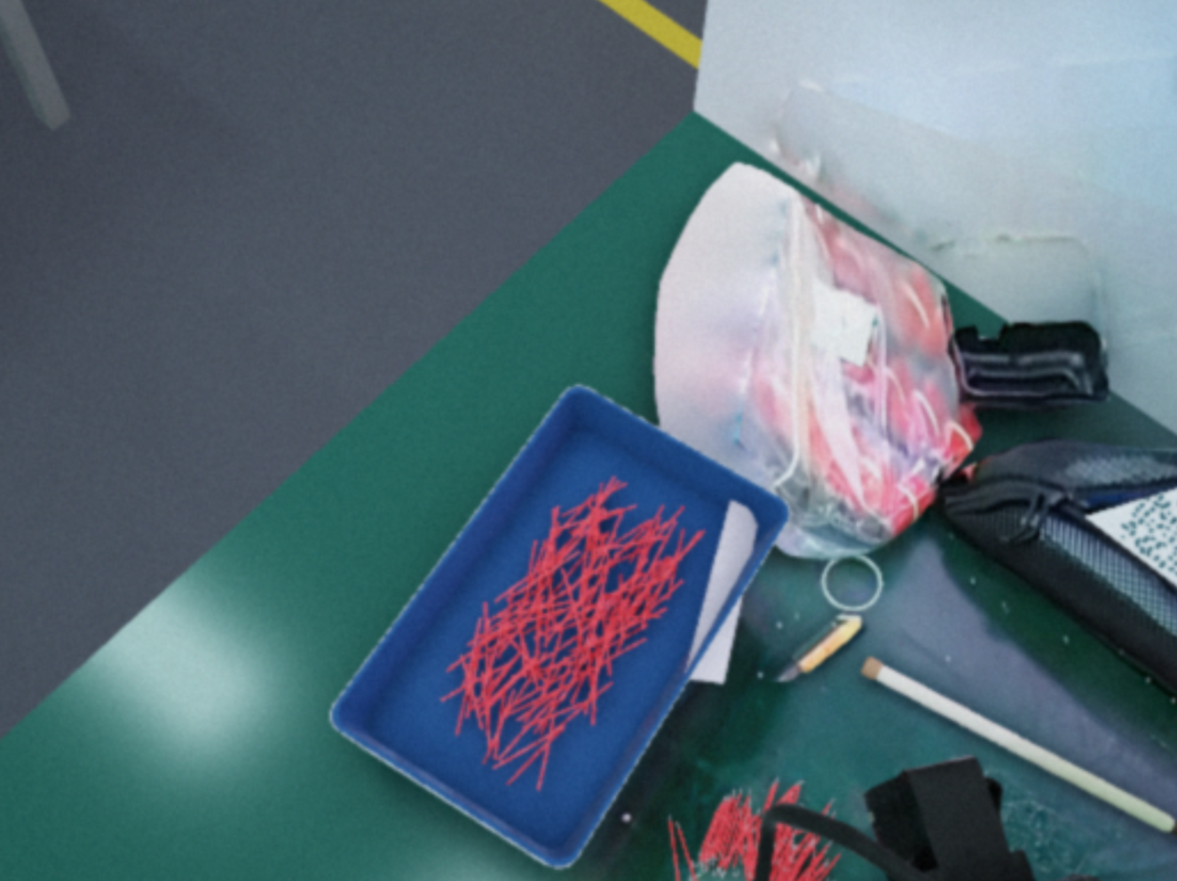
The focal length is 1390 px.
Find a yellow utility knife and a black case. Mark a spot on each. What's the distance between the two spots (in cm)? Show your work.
Yellow utility knife: at (825, 635), depth ~ 93.1 cm
Black case: at (1043, 385), depth ~ 97.8 cm
Offset in the image plane ~ 23.5 cm
Depth offset = 97.8 - 93.1 = 4.7 cm
Distance = sqrt(offset in the image plane**2 + depth offset**2) = sqrt(23.5**2 + 4.7**2) = 24.0 cm
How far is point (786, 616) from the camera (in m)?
0.943
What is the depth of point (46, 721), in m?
0.879
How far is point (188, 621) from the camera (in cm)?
91.3
